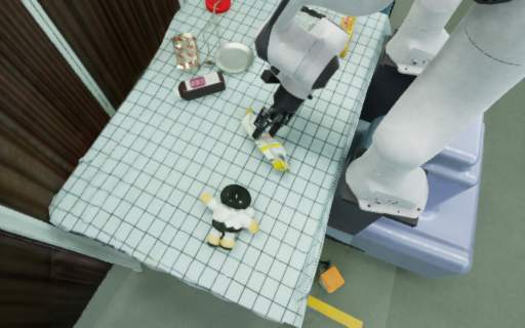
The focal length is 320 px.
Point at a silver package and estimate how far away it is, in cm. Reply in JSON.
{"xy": [188, 52], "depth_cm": 103.2}
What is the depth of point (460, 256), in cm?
114.6
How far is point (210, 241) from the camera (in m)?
0.796
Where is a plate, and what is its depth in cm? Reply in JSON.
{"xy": [236, 52], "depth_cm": 107.9}
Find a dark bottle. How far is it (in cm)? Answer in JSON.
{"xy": [214, 84], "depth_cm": 96.9}
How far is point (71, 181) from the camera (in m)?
0.879
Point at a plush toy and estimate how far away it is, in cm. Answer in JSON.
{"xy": [230, 221], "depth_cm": 78.5}
